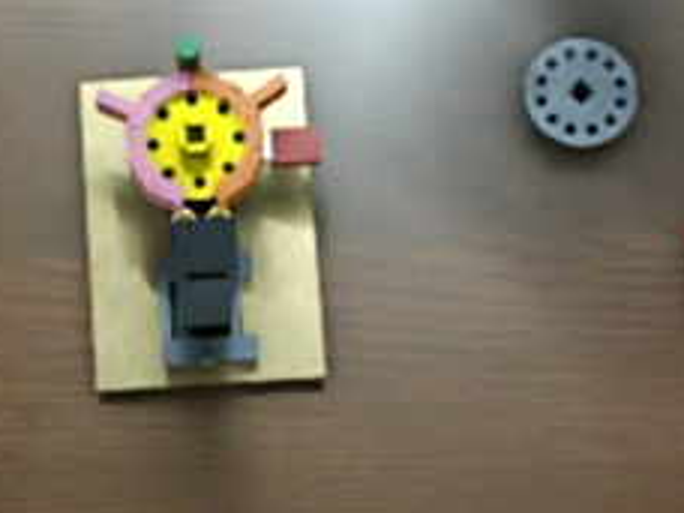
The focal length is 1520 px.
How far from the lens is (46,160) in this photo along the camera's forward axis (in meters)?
0.952

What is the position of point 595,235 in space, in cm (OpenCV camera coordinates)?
(15.5, -1.3, 97.4)

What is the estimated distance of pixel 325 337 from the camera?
94.7 cm

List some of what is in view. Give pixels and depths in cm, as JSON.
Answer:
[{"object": "black post", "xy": [199, 238], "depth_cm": 72.1}]

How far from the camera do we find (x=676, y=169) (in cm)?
98.6

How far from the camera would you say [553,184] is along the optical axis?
0.977m

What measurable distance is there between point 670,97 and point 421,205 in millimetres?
171

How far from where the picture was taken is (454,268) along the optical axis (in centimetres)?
96.2

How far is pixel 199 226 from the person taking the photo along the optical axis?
0.722 metres

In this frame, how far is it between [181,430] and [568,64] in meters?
0.330

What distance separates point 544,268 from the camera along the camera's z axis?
0.967 metres

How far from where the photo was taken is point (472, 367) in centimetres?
95.1

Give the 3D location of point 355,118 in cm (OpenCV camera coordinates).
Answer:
(0.8, -8.7, 97.4)
